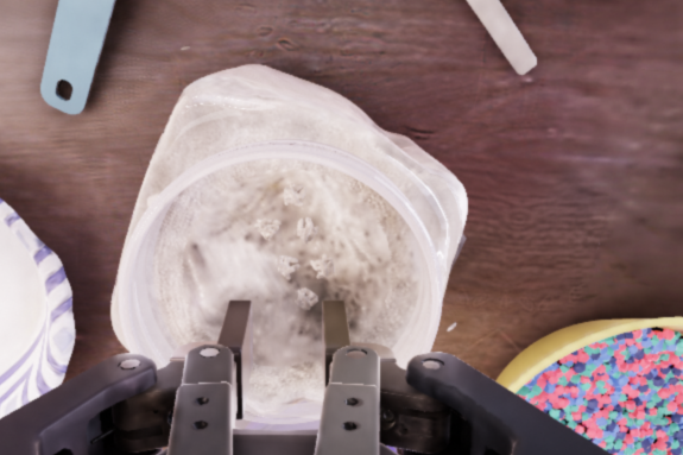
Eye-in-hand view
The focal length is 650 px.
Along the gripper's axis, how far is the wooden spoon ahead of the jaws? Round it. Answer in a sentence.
Measured along the approach axis, the fingertips are short of the wooden spoon by 12 cm.

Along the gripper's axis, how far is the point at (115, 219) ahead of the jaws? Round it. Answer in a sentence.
Measured along the approach axis, the fingertips are short of the point at (115, 219) by 12 cm.

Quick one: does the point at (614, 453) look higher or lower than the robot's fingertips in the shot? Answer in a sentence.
The point at (614, 453) is lower in the shot.

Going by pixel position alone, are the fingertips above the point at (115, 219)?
No.

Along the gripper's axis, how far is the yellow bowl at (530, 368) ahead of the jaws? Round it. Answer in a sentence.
Measured along the approach axis, the fingertips are short of the yellow bowl at (530, 368) by 6 cm.

